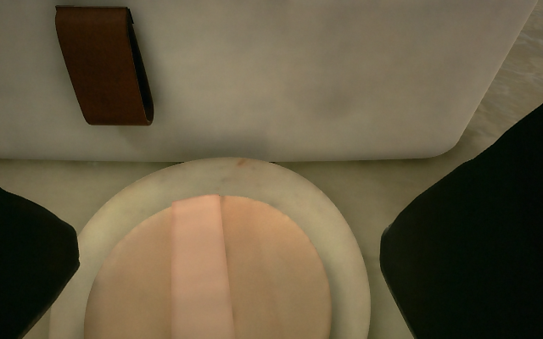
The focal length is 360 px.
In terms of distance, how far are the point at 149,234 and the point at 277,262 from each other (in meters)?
0.036

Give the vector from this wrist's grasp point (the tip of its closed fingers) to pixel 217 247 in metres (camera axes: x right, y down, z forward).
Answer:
(-0.005, 0.011, 0.012)

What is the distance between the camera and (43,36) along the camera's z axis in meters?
0.105

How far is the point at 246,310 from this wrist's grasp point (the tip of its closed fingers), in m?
0.024

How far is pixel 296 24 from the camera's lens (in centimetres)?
10.3

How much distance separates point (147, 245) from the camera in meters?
0.096

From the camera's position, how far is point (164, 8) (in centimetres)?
9.9

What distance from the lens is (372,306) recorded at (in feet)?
0.357

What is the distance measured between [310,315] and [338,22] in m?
0.080

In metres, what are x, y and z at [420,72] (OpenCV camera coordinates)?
(0.049, -0.032, 0.116)

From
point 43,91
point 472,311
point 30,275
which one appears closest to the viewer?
point 472,311

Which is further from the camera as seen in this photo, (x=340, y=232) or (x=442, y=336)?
(x=340, y=232)

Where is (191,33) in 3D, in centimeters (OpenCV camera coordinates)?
(-2.4, -4.0, 10.4)

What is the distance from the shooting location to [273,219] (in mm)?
102

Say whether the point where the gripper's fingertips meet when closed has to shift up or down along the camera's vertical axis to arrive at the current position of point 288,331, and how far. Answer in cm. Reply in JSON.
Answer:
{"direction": "down", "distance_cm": 2.8}

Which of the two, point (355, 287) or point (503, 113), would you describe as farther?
point (503, 113)

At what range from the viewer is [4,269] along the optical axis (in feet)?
0.204

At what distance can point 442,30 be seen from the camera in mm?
105

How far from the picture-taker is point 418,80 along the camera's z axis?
0.390ft

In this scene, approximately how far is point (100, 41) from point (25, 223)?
0.183 feet

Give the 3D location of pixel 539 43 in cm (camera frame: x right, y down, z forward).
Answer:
(15.9, -7.5, 21.2)

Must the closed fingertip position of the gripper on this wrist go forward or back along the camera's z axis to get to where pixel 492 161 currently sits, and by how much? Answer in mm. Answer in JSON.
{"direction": "back", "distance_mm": 39}

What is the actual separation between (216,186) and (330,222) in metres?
0.040

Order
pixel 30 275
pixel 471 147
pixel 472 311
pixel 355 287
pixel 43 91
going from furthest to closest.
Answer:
pixel 471 147, pixel 43 91, pixel 355 287, pixel 30 275, pixel 472 311

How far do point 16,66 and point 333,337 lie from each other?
12.4 centimetres

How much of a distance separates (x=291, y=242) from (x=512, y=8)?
92 mm

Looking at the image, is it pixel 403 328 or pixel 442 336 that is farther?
pixel 403 328
